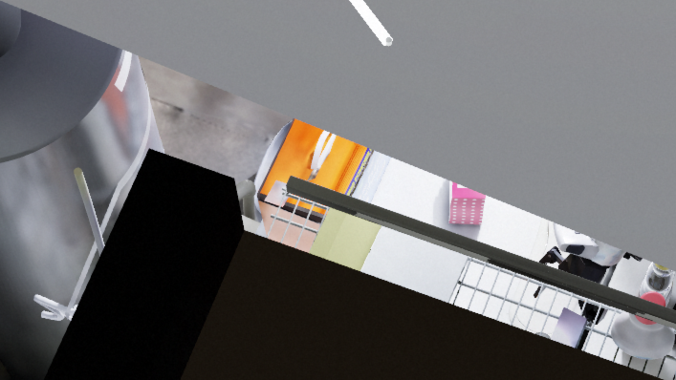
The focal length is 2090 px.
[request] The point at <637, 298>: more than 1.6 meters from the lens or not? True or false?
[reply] True
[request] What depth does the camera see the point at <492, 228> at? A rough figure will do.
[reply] Roughly 4.2 meters
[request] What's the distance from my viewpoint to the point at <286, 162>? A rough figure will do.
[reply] Roughly 4.0 meters
